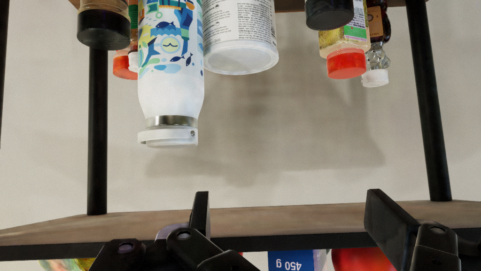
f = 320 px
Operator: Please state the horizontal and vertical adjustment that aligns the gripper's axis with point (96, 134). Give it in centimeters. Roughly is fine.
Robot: The alignment correction needed for point (96, 134) in the end effector's frame is 24cm left and 4cm down.
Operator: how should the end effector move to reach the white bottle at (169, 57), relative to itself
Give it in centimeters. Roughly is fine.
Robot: 9cm left, 7cm up and 21cm forward, relative to the hand.
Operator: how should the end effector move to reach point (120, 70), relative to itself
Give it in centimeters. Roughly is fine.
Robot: 18cm left, 5cm up and 33cm forward, relative to the hand.
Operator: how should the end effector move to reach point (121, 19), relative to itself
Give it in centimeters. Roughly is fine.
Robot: 14cm left, 11cm up and 21cm forward, relative to the hand.
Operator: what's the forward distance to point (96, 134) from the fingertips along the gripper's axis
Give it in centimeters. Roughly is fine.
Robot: Approx. 35cm.
